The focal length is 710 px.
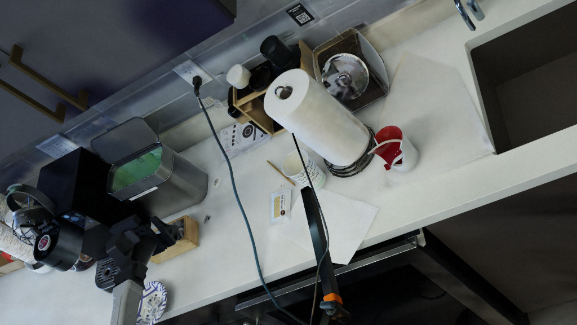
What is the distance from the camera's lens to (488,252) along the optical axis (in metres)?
1.929

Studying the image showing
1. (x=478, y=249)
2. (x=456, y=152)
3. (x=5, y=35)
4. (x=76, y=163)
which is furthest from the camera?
(x=76, y=163)

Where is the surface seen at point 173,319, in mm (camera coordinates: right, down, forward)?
(-359, 487, 2203)

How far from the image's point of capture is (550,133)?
1915 mm

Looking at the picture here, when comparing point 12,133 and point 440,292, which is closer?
point 12,133

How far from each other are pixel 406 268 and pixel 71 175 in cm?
106.7

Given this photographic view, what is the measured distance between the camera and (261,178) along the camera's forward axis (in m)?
2.170

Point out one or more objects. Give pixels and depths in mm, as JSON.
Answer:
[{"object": "steel recycle bin", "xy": [167, 184], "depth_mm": 2191}, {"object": "white mat", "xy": [411, 100], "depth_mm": 1953}, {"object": "power cable", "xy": [231, 169], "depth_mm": 2076}, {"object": "paper towel roll", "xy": [301, 109], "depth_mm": 1740}]

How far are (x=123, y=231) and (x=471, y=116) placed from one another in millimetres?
984

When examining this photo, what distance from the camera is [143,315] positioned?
219.3 cm

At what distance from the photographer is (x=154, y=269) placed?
227.1 centimetres

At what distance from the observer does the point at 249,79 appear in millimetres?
2082

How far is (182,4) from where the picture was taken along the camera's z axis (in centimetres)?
149.4

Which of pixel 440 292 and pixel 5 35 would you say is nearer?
pixel 5 35

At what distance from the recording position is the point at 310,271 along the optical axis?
1959 mm

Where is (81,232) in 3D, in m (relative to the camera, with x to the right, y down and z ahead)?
(-0.651, 0.219, 2.228)

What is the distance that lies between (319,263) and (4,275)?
1940 mm

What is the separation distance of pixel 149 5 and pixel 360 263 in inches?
33.70
